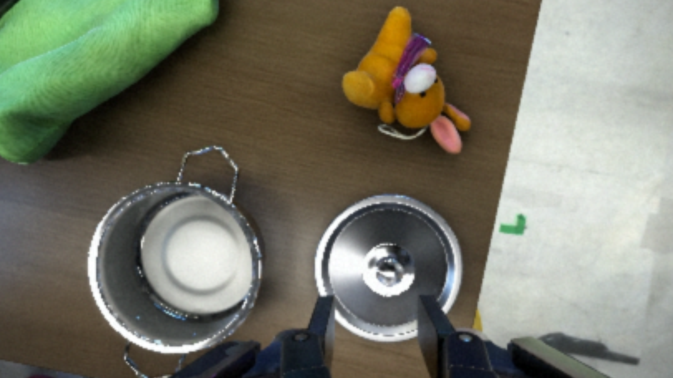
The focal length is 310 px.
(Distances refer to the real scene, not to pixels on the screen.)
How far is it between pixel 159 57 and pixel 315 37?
9.6cm

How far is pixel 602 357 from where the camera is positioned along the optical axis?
861mm

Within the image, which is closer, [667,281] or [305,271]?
[305,271]

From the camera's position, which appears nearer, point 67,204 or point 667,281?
point 67,204

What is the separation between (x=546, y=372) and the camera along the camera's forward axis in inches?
3.13

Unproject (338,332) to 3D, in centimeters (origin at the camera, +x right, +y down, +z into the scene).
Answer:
(0.3, 9.7, 21.0)

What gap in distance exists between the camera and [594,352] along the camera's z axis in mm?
862

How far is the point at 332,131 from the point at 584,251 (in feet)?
3.314

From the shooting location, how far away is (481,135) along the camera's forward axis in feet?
0.642

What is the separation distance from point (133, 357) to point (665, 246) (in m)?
1.274

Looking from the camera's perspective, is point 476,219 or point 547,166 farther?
point 547,166

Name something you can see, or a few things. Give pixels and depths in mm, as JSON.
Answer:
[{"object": "steel pot lid", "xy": [378, 254], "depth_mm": 200}, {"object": "orange plush toy", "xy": [377, 72], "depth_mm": 171}]

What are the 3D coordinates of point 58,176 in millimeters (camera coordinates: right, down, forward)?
(-185, -9, 223)

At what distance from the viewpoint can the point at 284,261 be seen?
0.693 ft

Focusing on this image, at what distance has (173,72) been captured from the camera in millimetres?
213

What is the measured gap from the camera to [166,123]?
0.215 m

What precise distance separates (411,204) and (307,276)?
0.278 feet

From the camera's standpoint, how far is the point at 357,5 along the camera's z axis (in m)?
0.200
